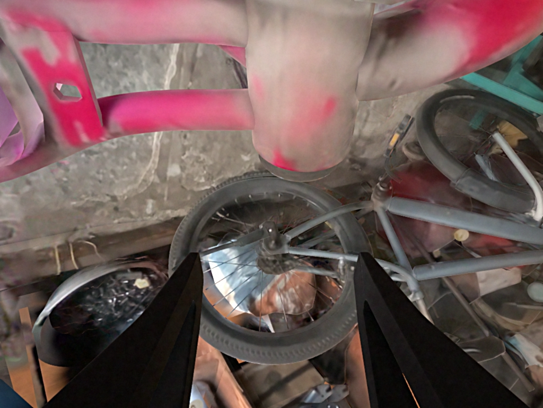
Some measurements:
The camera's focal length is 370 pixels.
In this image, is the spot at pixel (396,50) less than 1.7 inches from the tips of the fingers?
no
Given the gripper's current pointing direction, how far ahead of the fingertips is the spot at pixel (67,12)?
about 30 millimeters
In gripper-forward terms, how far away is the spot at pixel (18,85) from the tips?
about 33 millimeters
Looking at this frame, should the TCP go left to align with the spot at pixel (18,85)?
yes
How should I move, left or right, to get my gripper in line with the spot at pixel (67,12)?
left
